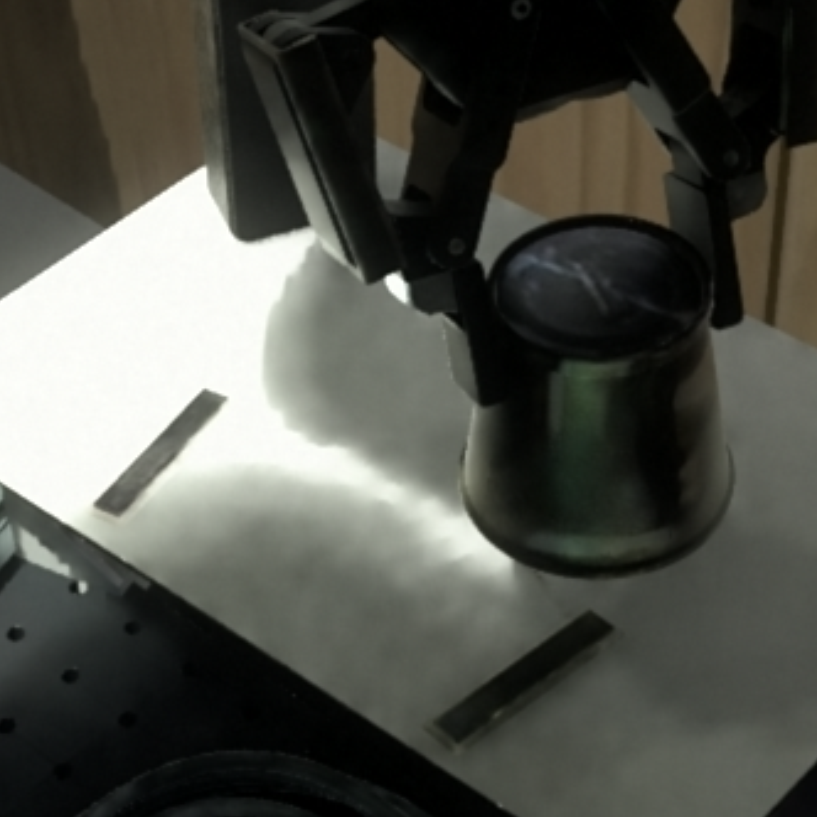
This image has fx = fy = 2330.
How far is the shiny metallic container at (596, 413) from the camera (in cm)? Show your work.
True span ≈ 9.2 cm
Edge pixels: (596, 214), (596, 580)
Span in pixels = 580 − 214 = 366 px
Distance = focal length × true span ÷ span in pixels = 2330 × 9.2 ÷ 366 = 58.6 cm
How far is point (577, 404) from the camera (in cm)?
56.0
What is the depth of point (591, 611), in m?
0.63
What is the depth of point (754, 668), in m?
0.62
